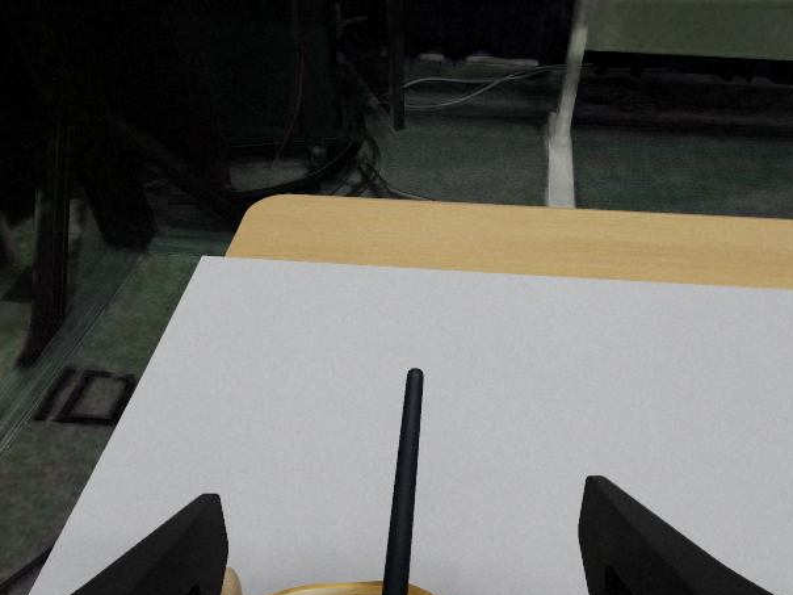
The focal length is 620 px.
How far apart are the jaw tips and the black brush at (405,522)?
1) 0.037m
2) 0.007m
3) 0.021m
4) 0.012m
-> 1
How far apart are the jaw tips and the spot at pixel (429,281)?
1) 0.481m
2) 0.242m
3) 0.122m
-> 2
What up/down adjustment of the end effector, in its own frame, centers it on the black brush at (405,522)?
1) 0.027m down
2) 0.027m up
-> 1
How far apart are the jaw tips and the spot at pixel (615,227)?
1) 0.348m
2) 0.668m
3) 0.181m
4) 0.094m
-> 1
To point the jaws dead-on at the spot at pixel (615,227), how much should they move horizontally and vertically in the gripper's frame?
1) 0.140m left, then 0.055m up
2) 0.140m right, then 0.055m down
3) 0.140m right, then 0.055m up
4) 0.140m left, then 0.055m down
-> 2
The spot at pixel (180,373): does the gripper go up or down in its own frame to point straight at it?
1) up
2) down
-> 2
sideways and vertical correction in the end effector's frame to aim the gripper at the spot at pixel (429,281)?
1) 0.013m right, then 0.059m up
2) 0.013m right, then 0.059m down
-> 2
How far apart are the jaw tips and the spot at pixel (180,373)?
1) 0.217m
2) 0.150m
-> 1
